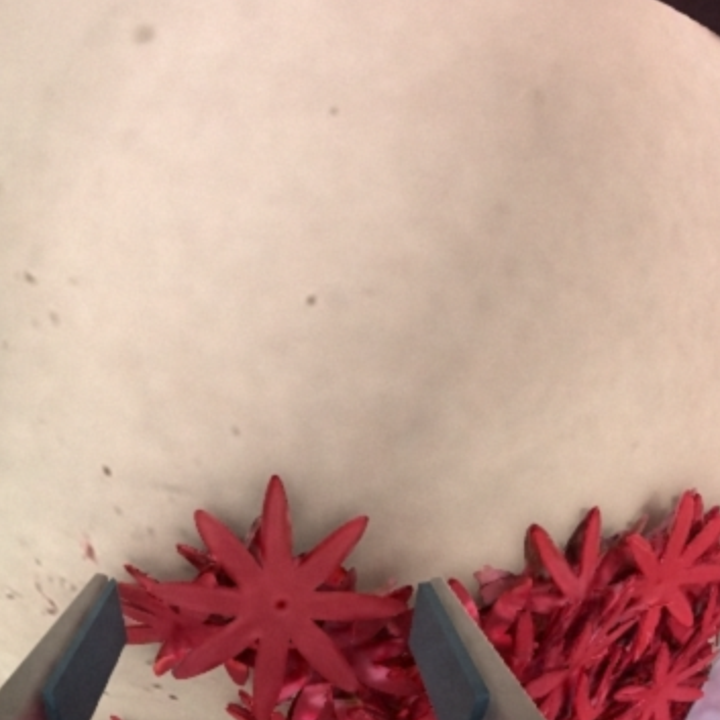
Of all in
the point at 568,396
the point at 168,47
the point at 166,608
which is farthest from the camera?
the point at 568,396

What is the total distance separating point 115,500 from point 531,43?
185mm

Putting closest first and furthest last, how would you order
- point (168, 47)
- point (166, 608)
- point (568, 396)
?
1. point (168, 47)
2. point (166, 608)
3. point (568, 396)

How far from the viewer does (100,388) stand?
0.110 meters

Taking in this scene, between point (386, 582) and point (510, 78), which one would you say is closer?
point (510, 78)

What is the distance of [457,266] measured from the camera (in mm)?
118

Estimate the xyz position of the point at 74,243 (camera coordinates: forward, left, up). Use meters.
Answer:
(0.100, 0.074, 0.030)

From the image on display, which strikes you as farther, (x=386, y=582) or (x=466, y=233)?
(x=386, y=582)

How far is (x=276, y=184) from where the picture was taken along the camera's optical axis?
0.105m

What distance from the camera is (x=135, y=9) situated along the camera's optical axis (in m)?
0.086

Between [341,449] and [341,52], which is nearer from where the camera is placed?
[341,52]

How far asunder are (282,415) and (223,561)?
0.043m

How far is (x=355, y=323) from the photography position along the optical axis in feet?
0.385

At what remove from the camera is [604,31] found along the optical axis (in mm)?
108

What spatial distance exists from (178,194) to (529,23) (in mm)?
114

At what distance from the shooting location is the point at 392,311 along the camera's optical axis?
0.387ft

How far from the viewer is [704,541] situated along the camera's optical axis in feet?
0.440

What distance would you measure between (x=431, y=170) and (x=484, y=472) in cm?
8.8

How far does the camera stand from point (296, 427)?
122mm

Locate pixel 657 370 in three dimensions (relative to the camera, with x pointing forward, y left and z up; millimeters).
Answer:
(139, -106, -5)

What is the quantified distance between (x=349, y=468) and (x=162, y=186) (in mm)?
91

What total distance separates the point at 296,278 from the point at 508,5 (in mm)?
105

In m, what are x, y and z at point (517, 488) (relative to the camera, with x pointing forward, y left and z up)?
(0.139, -0.052, -0.041)
